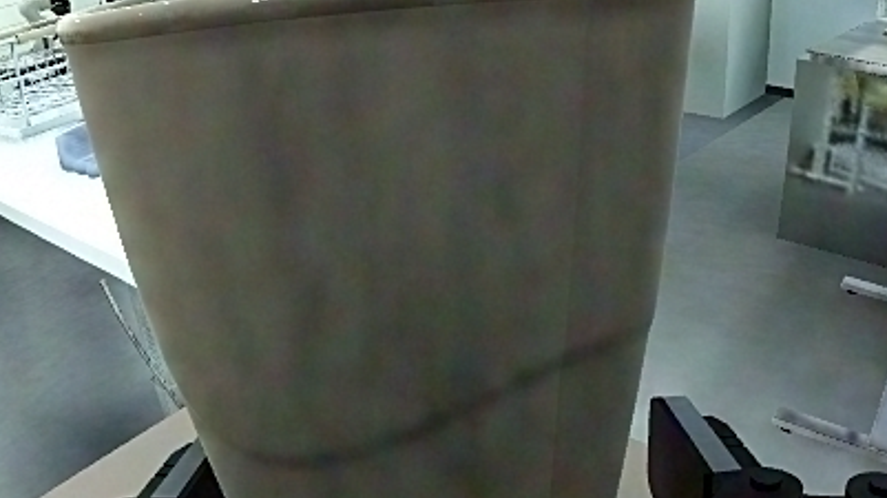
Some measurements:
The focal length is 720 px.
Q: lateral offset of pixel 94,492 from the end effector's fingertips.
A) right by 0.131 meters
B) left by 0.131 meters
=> B
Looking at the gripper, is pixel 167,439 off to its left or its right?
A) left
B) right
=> A
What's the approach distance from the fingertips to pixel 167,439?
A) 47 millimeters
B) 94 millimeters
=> B
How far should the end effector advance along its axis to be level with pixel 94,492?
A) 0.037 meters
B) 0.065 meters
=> B
